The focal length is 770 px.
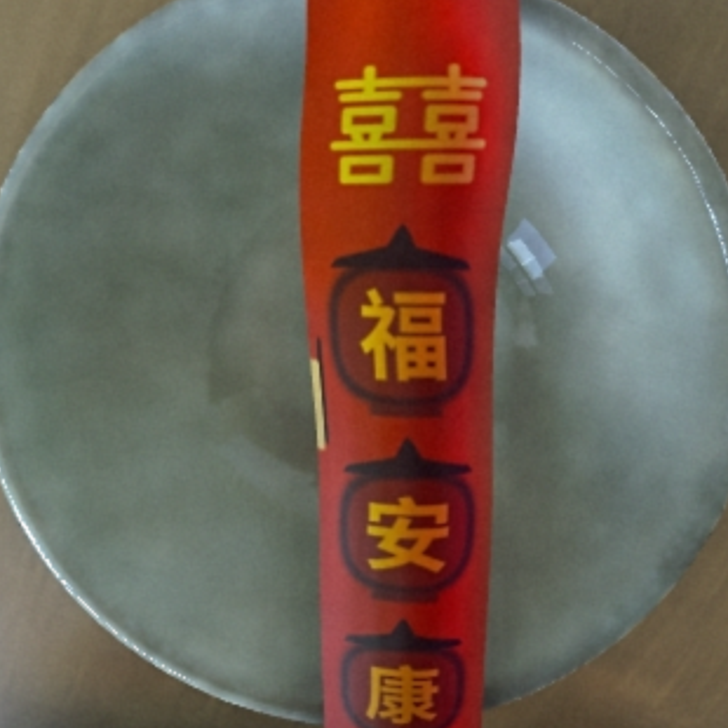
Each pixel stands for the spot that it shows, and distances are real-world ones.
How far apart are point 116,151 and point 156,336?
0.142 ft

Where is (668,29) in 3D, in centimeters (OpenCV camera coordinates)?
(7.0, -7.8, 15.9)

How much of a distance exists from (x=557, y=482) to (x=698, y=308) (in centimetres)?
4.9

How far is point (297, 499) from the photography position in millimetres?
167

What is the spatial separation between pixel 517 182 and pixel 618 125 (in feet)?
0.108

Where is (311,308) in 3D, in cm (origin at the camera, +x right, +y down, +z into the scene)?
(-0.7, -0.7, 9.8)

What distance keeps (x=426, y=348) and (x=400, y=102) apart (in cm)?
3.0

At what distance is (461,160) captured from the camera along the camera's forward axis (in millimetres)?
89

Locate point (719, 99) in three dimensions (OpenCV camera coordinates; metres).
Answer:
(0.084, -0.062, 0.162)

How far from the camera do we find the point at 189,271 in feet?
0.513

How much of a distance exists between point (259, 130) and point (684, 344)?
88 millimetres

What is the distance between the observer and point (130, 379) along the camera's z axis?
15.1cm

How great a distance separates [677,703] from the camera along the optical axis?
0.655 ft

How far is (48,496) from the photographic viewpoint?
12.8cm

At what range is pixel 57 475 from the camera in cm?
13.2

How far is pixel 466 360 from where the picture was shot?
0.096 meters

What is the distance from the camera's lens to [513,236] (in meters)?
0.155

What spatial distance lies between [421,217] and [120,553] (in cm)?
8.8
